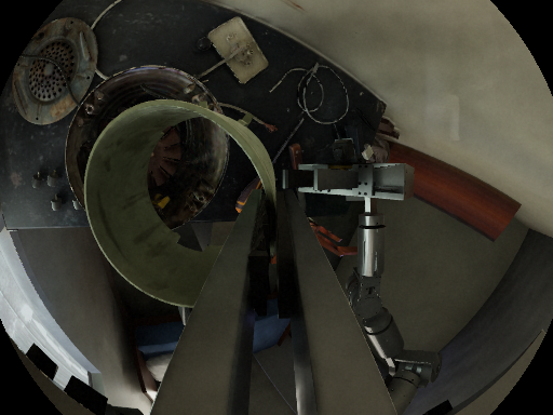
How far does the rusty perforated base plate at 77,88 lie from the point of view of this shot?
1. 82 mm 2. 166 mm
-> 2.
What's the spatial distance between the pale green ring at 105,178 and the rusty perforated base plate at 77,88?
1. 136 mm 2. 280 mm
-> 2.
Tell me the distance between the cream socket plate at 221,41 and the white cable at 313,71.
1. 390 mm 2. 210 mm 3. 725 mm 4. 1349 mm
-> 2.
